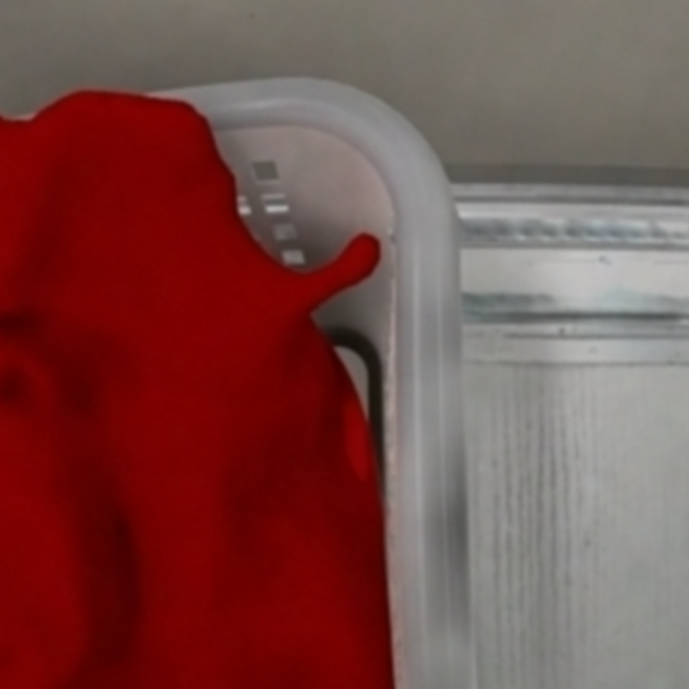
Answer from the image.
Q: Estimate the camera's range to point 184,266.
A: It's about 152 millimeters away.
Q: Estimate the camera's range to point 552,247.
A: It's about 256 millimeters away.
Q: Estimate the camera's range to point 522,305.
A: It's about 244 millimeters away.
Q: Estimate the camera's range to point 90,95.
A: It's about 143 millimeters away.
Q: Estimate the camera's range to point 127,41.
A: It's about 219 millimeters away.
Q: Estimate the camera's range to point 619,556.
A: It's about 204 millimeters away.
